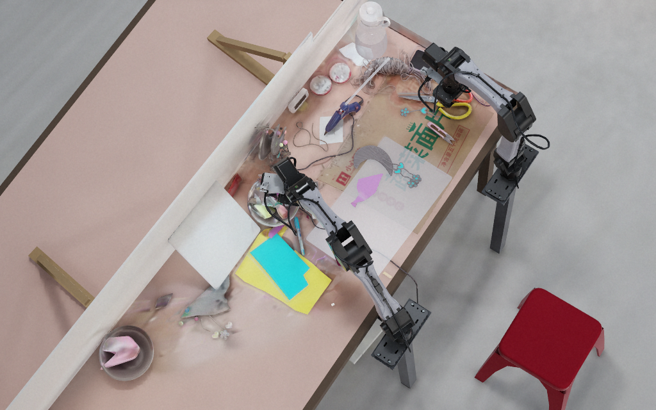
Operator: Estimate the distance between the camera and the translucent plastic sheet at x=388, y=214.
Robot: about 11.5 feet
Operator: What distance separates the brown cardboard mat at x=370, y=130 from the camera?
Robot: about 11.9 feet
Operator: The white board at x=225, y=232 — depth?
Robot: about 11.3 feet
